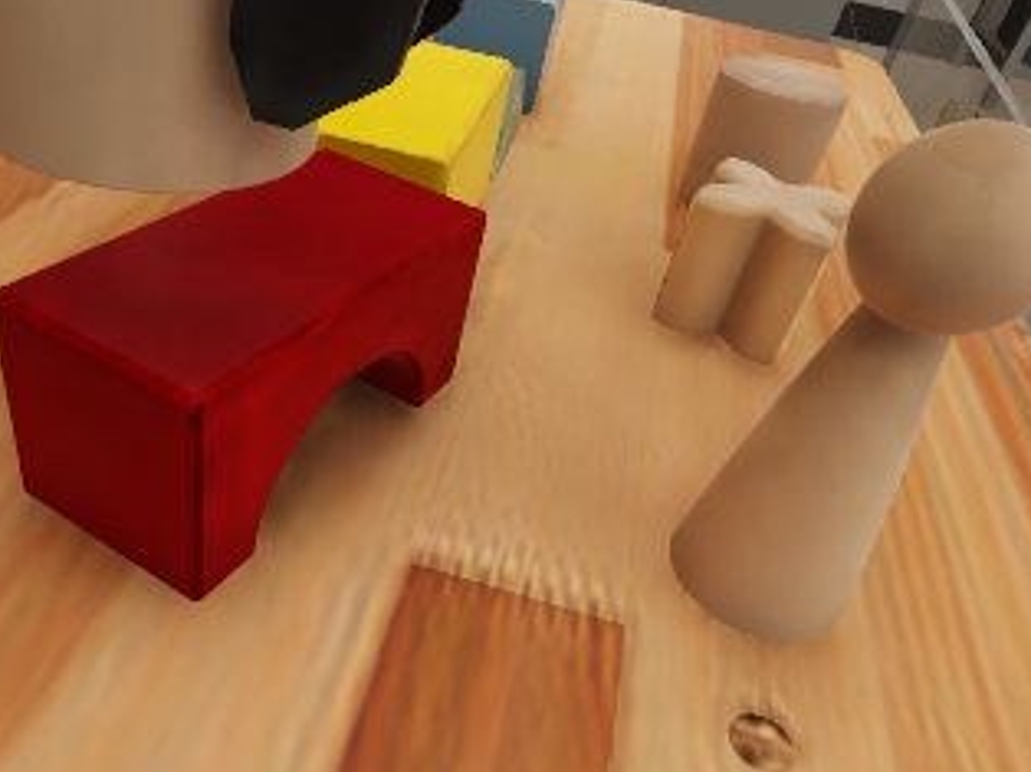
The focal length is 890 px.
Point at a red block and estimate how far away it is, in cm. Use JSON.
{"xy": [146, 333], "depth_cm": 9.2}
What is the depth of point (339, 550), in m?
0.114
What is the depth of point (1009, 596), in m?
0.125
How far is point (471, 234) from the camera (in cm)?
12.3
